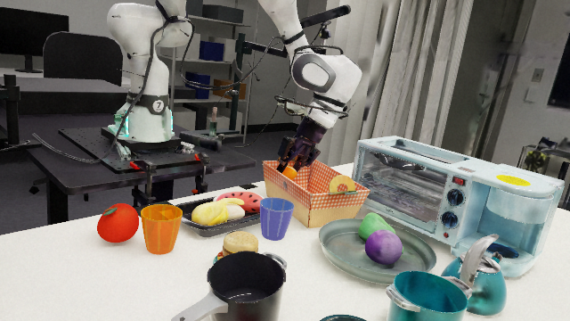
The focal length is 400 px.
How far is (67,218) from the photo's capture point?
79.12 inches

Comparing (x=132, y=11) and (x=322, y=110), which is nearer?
(x=322, y=110)

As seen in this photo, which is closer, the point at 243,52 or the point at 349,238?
the point at 349,238

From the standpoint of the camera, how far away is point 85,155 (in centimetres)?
118.6

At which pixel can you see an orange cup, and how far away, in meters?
(158, 232), 0.761 meters

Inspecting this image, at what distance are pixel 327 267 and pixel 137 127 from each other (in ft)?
2.359

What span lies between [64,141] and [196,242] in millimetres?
711

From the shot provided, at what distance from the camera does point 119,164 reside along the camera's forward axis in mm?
1116

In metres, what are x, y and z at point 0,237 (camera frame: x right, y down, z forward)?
(-0.546, 0.148, 0.776)

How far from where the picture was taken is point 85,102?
1.673 metres

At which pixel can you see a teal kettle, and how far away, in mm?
[493,304], 722 mm

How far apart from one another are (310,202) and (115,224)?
1.390 ft

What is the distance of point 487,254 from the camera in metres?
0.879

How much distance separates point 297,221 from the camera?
1.022 m

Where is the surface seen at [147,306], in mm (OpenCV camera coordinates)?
(-217, 230, 639)

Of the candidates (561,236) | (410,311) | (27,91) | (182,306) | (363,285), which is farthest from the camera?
(27,91)

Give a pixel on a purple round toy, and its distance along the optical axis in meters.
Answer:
(385, 248), 0.822 meters

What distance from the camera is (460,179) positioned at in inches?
35.18

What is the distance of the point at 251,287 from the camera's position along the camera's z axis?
2.219 feet

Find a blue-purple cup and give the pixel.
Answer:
(275,231)

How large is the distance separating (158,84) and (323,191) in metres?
0.575
